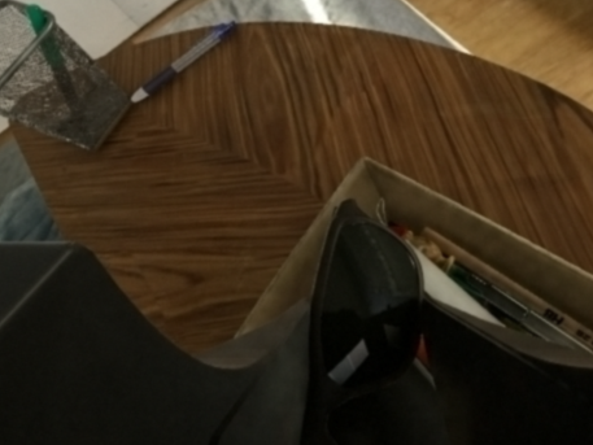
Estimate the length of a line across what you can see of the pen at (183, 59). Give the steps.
Real size: about 13.9 cm
Opposite edges: (132, 99), (234, 21)
Size in pixels = sqrt((234 - 132)^2 + (99 - 21)^2) = 128 px
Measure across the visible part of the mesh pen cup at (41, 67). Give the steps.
Real size: about 8.6 cm
Opposite edges: (11, 119), (63, 31)
Size in pixels = sqrt((63 - 11)^2 + (119 - 31)^2) = 102 px
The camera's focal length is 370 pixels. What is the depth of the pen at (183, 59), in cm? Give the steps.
Distance from the camera = focal length * real size / size in pixels = 370 * 13.9 / 128 = 40.2 cm
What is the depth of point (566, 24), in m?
1.410
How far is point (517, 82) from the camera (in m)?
0.304
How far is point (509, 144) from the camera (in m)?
0.286
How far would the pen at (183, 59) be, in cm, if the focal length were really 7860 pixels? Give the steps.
Distance from the camera = focal length * real size / size in pixels = 7860 * 13.9 / 128 = 853.5 cm
